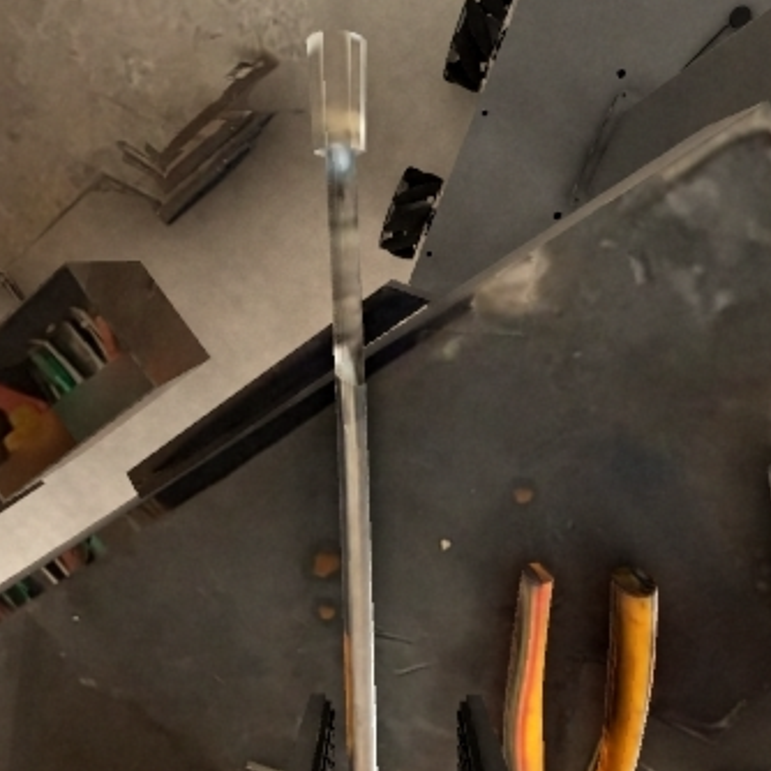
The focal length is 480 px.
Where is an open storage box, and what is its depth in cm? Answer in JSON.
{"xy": [63, 352], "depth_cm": 51.4}
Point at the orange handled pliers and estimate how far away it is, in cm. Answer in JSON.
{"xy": [619, 765], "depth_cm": 20.3}
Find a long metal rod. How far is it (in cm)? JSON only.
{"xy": [345, 49], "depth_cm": 16.8}
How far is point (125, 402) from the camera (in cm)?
51.8
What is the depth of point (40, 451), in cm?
49.2
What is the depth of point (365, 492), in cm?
19.3
